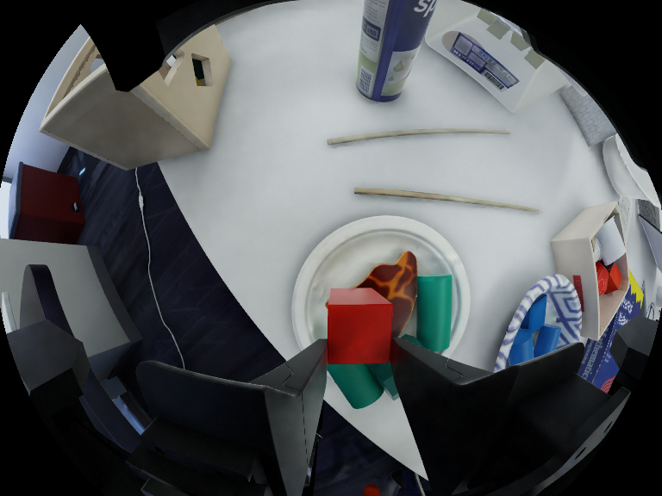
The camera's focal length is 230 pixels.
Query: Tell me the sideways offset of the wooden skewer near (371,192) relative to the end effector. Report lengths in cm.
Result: right by 2.0 cm
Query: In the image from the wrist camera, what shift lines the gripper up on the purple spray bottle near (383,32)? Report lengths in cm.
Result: right by 2.5 cm, then up by 19.8 cm
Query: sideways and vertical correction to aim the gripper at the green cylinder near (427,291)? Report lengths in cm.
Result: right by 6.0 cm, then up by 1.0 cm
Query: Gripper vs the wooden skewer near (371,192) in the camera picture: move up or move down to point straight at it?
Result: up
